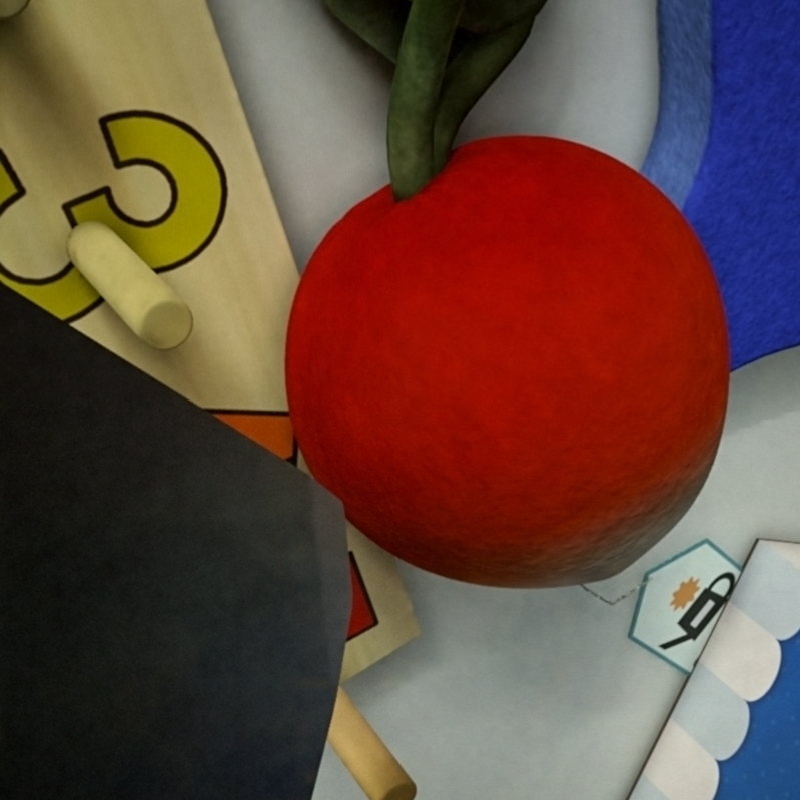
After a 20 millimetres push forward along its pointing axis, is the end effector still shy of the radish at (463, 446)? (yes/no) Yes.
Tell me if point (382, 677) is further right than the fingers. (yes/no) No.
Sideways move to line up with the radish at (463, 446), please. Left: 18 millimetres.
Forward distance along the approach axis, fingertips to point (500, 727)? 129 millimetres.
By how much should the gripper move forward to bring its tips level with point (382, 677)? 111 millimetres.
